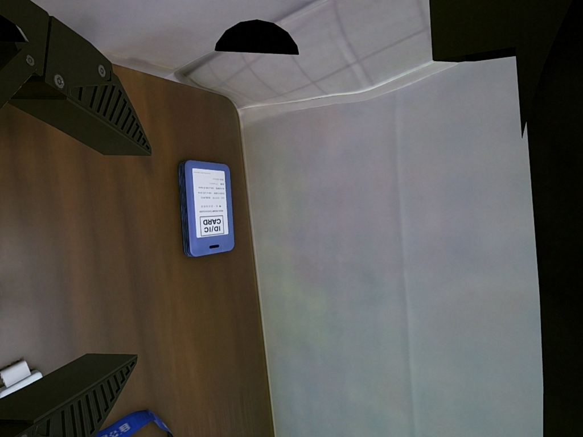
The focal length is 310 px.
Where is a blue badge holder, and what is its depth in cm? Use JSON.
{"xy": [208, 181], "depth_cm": 37.4}
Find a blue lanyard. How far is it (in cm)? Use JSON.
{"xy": [120, 429], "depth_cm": 28.7}
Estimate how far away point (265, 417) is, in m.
0.46
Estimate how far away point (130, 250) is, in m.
0.31
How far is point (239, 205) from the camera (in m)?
0.44
